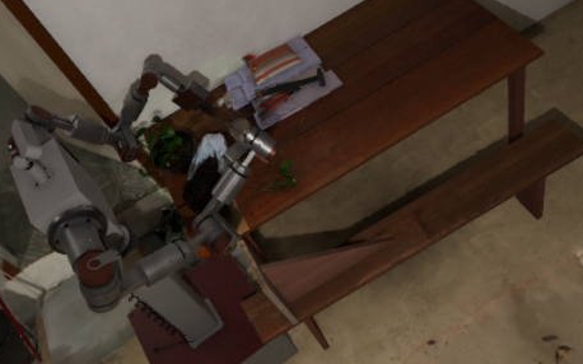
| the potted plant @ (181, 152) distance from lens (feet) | 8.4 |
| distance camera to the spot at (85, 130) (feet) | 7.3 |
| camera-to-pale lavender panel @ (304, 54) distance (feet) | 9.0 |
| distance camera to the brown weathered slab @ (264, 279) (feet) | 7.0 |
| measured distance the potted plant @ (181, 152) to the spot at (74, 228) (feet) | 2.9 |
